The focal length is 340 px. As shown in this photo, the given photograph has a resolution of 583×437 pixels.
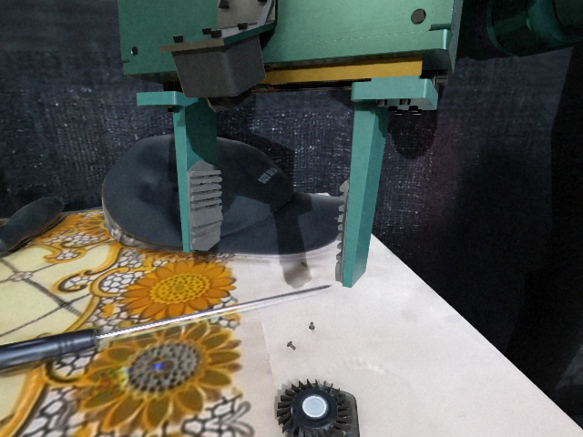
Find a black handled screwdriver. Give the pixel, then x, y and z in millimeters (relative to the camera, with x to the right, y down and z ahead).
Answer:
(67, 340), at (-122, 67, 188)

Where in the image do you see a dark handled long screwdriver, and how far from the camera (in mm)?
(43, 212), 348 mm

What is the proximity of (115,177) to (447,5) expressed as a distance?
0.332 metres

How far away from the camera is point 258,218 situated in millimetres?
327

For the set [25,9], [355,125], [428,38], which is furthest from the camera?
[25,9]

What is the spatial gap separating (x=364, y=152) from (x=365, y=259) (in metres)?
0.053

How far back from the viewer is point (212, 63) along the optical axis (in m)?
0.113

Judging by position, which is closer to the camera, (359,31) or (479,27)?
(359,31)

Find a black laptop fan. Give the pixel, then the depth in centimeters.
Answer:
(322, 407), 15.0 centimeters

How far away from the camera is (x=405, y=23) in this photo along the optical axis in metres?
0.112

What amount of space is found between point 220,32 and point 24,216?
1.069 ft

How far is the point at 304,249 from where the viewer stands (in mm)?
295

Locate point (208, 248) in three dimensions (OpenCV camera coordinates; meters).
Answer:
(-0.048, 0.017, 0.198)

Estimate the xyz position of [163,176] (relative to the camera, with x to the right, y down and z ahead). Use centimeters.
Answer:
(-13.7, -4.5, 36.8)

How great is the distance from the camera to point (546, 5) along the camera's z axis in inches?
9.89

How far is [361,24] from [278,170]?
0.883 feet

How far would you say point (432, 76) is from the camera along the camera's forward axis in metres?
0.132

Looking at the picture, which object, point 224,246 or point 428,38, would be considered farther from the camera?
point 224,246

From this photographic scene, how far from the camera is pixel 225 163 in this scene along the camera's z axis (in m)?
0.342

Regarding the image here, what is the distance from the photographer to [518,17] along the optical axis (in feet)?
0.871
